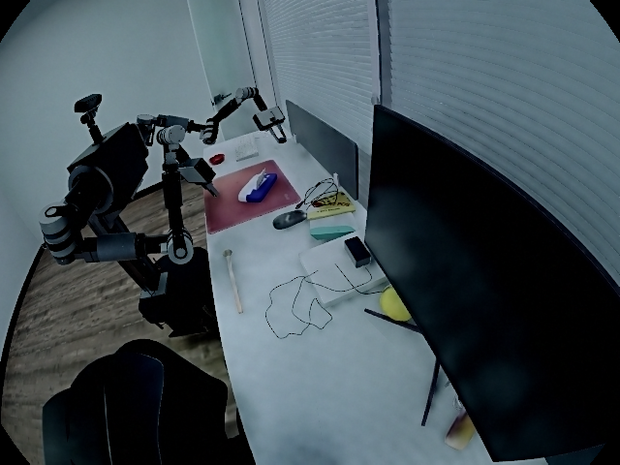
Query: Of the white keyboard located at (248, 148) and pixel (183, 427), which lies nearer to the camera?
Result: I'd say pixel (183, 427).
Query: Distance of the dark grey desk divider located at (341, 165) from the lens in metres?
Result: Around 0.937 m.
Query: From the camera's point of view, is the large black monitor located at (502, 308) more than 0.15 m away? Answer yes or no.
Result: yes
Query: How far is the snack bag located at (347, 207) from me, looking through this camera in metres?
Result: Its depth is about 0.902 m.
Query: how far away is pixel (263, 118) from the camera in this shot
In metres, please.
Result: Pixel (263, 118) sits about 1.120 m away.
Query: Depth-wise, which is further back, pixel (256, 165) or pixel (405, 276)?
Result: The farther one is pixel (256, 165).
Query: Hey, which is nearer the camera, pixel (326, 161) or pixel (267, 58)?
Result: The closer one is pixel (326, 161).
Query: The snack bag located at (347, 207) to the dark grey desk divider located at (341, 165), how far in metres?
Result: Approximately 0.174 m.
